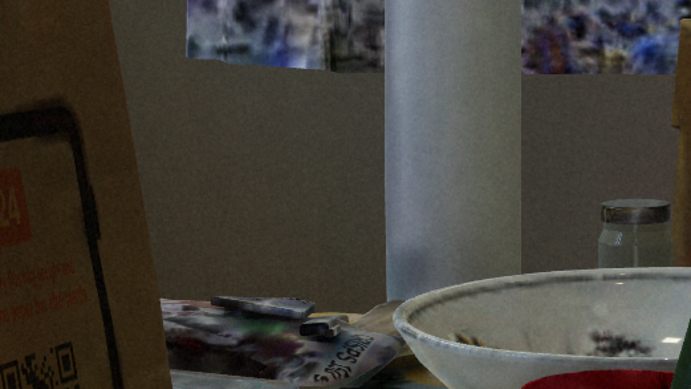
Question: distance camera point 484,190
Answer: Around 2.35 m.

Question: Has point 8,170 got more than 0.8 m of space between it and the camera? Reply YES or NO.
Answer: YES.

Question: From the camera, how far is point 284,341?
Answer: Around 2.22 m.

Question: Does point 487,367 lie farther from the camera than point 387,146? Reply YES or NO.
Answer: NO.

